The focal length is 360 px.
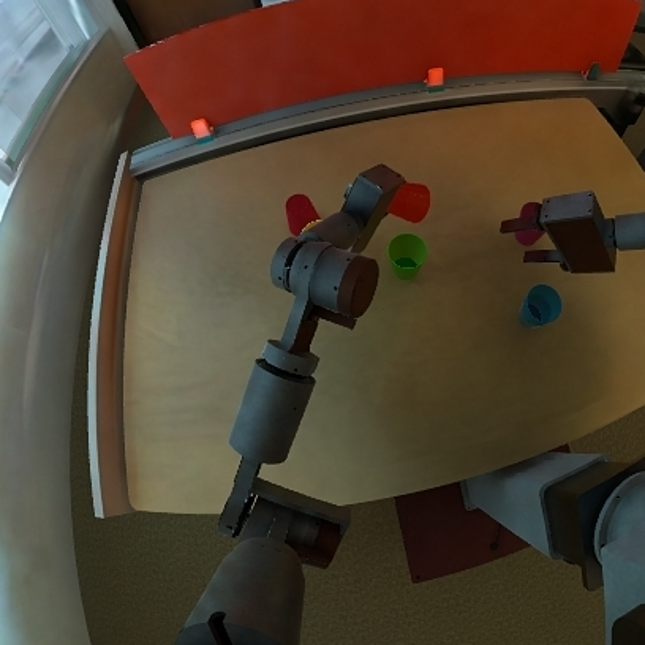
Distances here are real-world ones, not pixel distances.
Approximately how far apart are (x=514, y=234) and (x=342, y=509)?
666 mm

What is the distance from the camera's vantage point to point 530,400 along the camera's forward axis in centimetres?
62.5

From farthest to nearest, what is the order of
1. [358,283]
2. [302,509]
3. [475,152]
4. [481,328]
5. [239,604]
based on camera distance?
[475,152], [481,328], [302,509], [358,283], [239,604]

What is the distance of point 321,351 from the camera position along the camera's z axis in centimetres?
72.2

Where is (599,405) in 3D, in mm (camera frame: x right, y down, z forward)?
(567, 195, 590)

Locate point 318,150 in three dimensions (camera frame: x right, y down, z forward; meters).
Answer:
(-0.010, -0.448, 0.878)

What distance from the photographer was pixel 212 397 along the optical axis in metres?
0.73

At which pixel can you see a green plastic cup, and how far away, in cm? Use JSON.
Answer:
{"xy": [402, 263], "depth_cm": 74.9}

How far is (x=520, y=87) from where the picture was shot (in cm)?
81.5

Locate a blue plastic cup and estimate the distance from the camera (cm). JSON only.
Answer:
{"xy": [546, 301], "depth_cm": 63.1}

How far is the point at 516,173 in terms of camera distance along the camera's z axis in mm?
772

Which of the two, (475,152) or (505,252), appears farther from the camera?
(475,152)

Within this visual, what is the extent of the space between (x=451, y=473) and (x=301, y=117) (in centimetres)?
92.9

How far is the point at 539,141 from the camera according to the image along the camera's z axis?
0.79 meters

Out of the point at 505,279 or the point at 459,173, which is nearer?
the point at 505,279

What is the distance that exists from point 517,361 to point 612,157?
71.0 centimetres

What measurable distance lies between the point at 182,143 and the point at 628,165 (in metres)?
1.34

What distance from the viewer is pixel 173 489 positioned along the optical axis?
0.68m

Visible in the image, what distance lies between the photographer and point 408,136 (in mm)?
851
